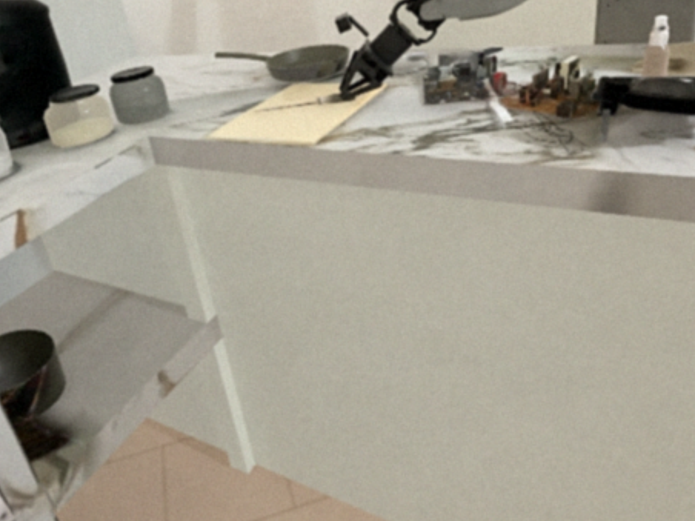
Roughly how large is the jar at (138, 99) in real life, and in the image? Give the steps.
Actual size ≈ 11.5 cm
Endpoints: (131, 69), (145, 122)
Apparent size = √((145 − 131)² + (122 − 69)²) = 55 px
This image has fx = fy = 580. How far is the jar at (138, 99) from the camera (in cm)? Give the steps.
Distance = focal length × actual size ÷ apparent size = 580 × 11.5 ÷ 55 = 121.3 cm
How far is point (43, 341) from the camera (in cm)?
126.6
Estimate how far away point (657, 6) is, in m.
1.166
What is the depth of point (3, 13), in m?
1.086
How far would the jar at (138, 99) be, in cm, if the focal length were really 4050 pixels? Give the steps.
Distance = focal length × actual size ÷ apparent size = 4050 × 11.5 ÷ 55 = 846.8 cm
